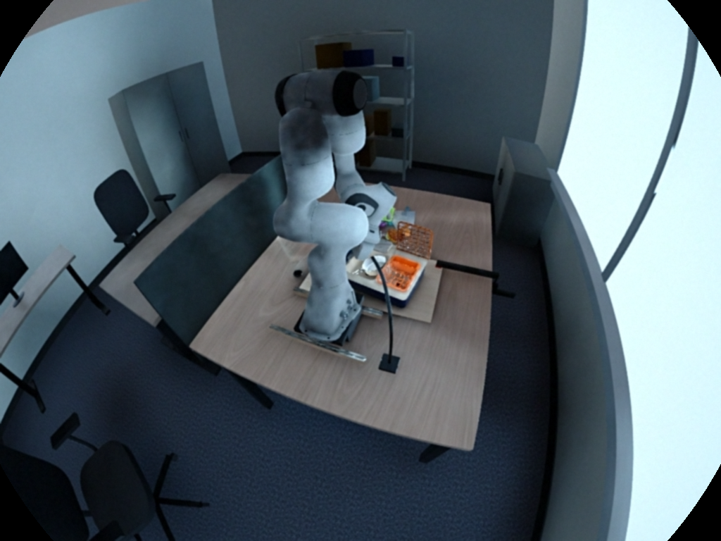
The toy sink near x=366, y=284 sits 102.9 cm from the camera.
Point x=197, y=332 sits 100.9 cm from the camera.
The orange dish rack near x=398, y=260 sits 111.1 cm from the camera.
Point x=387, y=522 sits 100.5 cm from the camera.
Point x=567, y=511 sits 69.7 cm from the camera.
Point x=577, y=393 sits 109.8 cm from the camera.
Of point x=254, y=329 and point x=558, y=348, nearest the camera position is point x=254, y=329.
